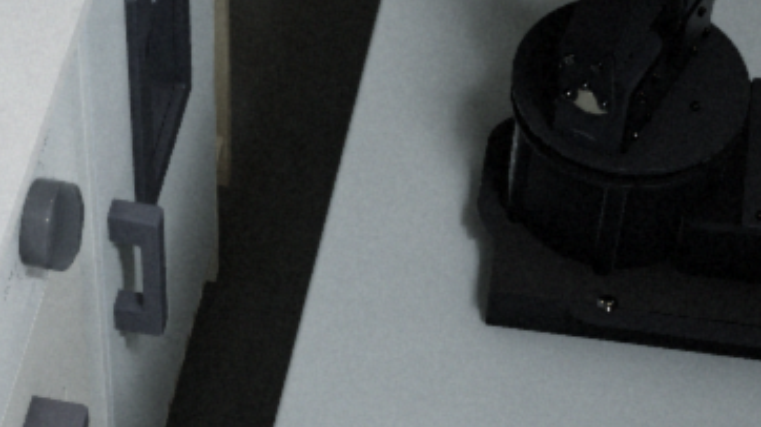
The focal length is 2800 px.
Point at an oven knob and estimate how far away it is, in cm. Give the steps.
Location: (55, 245)
Edge pixels: (45, 268), (59, 181)
Apparent size = √((59 − 45)² + (268 − 181)²) = 88 px
Physical size ≈ 3.8 cm
Depth = focal length × physical size ÷ apparent size = 2800 × 3.8 ÷ 88 = 120.9 cm
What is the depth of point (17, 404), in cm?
125.1
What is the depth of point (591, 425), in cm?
120.1
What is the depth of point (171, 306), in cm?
163.1
